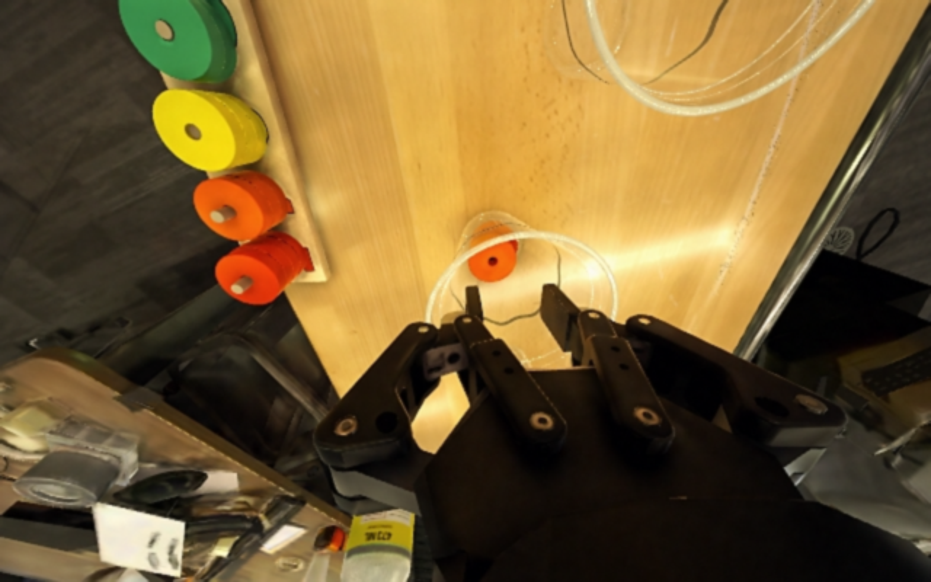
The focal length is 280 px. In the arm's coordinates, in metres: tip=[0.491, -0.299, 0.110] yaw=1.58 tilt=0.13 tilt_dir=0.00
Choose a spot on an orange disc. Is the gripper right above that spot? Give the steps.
Orange disc: pixel (239, 194)
Where the gripper would land: (493, 255)
Offset right in the image ≈ -0.152 m
Offset up in the image ≈ 0.056 m
Image right, in the arm's axes = (cos(yaw), sin(yaw)) = (cos(1.58), sin(1.58)) = (-0.009, 1.000)
Image up, in the arm's axes = (-sin(yaw), cos(yaw)) = (-1.000, -0.009)
Move = offset right × image right + offset up × image up = -0.152 × (-0.009, 1.000) + 0.056 × (-1.000, -0.009) = (-0.055, -0.153) m
Target = tip + move = (0.491, -0.299) + (-0.055, -0.153) = (0.436, -0.452) m
Length of the move = √((-0.055)² + (-0.153)²) = 0.163 m
Lined up (within 0.02 m)? 0.163 ≥ 0.02, so no
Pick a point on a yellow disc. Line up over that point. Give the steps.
Yellow disc: pixel (169, 106)
Where the gripper would land: (493, 255)
Offset right in the image ≈ -0.168 m
Offset up in the image ≈ 0.099 m
Image right, in the arm's axes = (cos(yaw), sin(yaw)) = (cos(1.58), sin(1.58)) = (-0.009, 1.000)
Image up, in the arm's axes = (-sin(yaw), cos(yaw)) = (-1.000, -0.009)
Move = offset right × image right + offset up × image up = -0.168 × (-0.009, 1.000) + 0.099 × (-1.000, -0.009) = (-0.097, -0.169) m
Target = tip + move = (0.491, -0.299) + (-0.097, -0.169) = (0.394, -0.468) m
Length of the move = √((-0.097)² + (-0.169)²) = 0.195 m
Lined up already (within 0.02 m)? 0.195 ≥ 0.02, so no
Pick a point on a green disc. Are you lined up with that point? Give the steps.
Green disc: pixel (195, 45)
Where the gripper would land: (493, 255)
Offset right in the image ≈ -0.151 m
Offset up in the image ≈ 0.123 m
Image right, in the arm's axes = (cos(yaw), sin(yaw)) = (cos(1.58), sin(1.58)) = (-0.009, 1.000)
Image up, in the arm's axes = (-sin(yaw), cos(yaw)) = (-1.000, -0.009)
Move = offset right × image right + offset up × image up = -0.151 × (-0.009, 1.000) + 0.123 × (-1.000, -0.009) = (-0.122, -0.152) m
Target = tip + move = (0.491, -0.299) + (-0.122, -0.152) = (0.369, -0.451) m
Length of the move = √((-0.122)² + (-0.152)²) = 0.195 m
Lined up (within 0.02 m)? 0.195 ≥ 0.02, so no
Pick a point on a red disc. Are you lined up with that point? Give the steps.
Red disc: pixel (265, 274)
Where the gripper would land: (493, 255)
Offset right in the image ≈ -0.150 m
Offset up in the image ≈ 0.010 m (measured parallel to the ground, though from here the point appears below the landing spot)
Image right, in the arm's axes = (cos(yaw), sin(yaw)) = (cos(1.58), sin(1.58)) = (-0.009, 1.000)
Image up, in the arm's axes = (-sin(yaw), cos(yaw)) = (-1.000, -0.009)
Move = offset right × image right + offset up × image up = -0.150 × (-0.009, 1.000) + 0.010 × (-1.000, -0.009) = (-0.009, -0.150) m
Target = tip + move = (0.491, -0.299) + (-0.009, -0.150) = (0.482, -0.449) m
Length of the move = √((-0.009)² + (-0.150)²) = 0.150 m
Lined up (within 0.02 m)? 0.150 ≥ 0.02, so no
